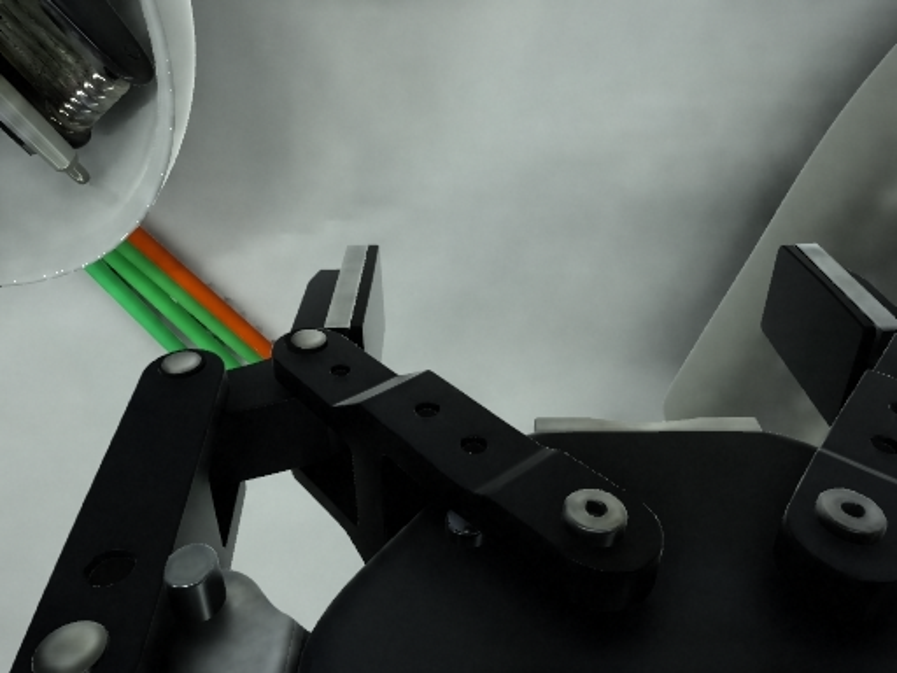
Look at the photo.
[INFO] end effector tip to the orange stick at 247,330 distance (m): 0.20
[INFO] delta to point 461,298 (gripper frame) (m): 0.02 left, 0.08 down and 0.13 forward
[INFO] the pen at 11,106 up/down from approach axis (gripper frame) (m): 0.02 up
